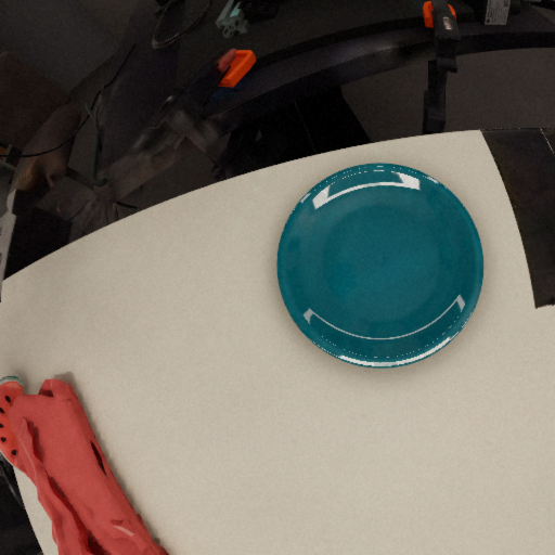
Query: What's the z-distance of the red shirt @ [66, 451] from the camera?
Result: Approximately 0.150 m
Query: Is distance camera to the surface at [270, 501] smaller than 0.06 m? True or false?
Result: False
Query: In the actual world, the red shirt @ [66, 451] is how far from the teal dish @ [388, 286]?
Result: Approximately 0.258 m
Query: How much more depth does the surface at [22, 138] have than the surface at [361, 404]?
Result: Approximately 0.809 m
